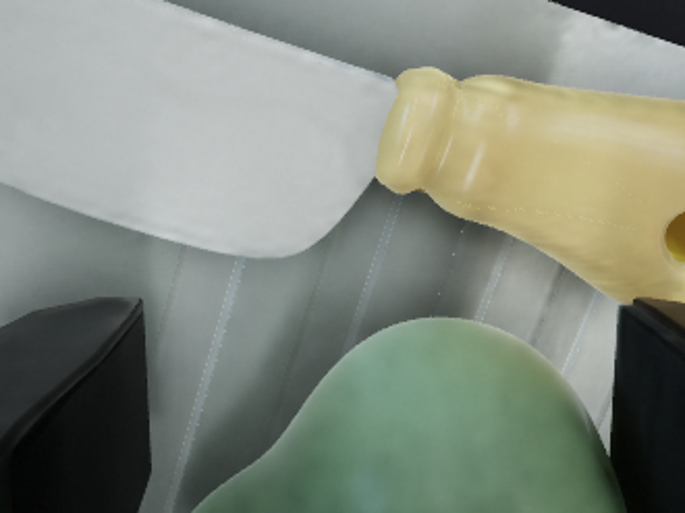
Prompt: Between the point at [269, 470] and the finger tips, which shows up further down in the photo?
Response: the point at [269, 470]

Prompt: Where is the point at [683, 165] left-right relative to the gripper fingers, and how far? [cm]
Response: right 4 cm

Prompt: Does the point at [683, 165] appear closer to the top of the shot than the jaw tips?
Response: yes

